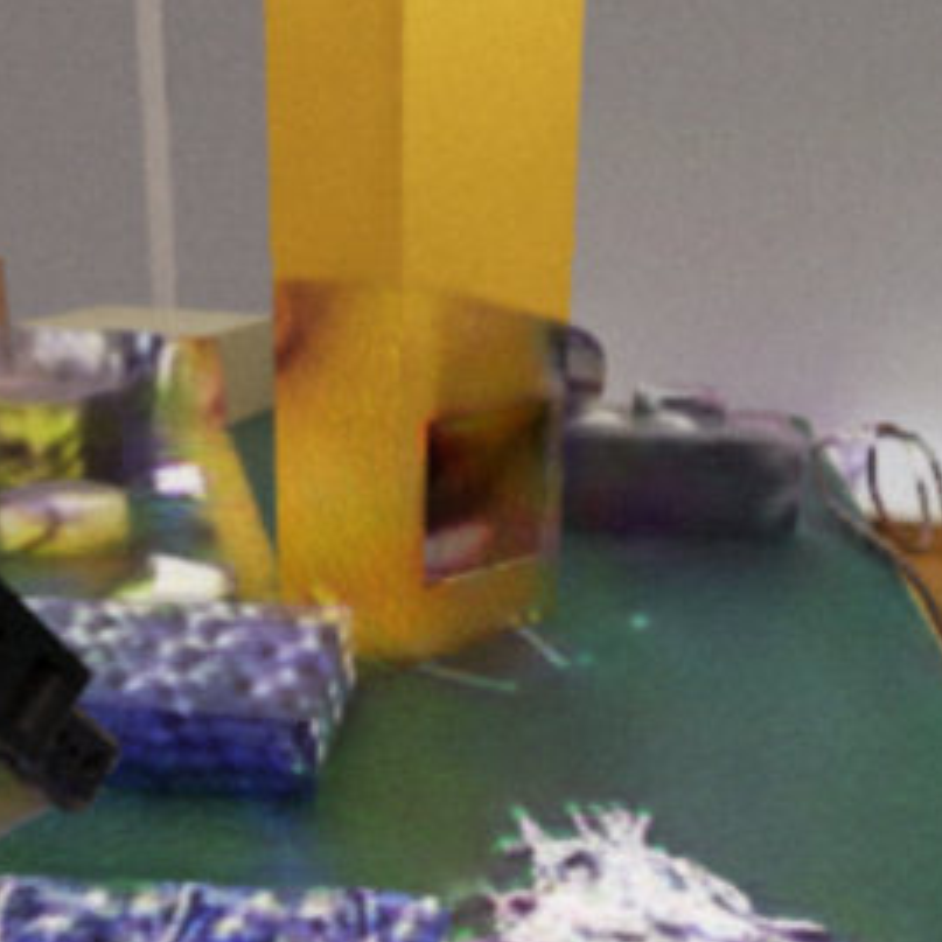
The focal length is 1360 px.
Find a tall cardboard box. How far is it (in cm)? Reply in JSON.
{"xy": [414, 26], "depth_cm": 59.2}
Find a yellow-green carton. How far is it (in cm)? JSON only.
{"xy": [19, 421], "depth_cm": 98.8}
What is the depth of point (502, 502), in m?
0.77
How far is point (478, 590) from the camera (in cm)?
71.3
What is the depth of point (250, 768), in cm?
54.4
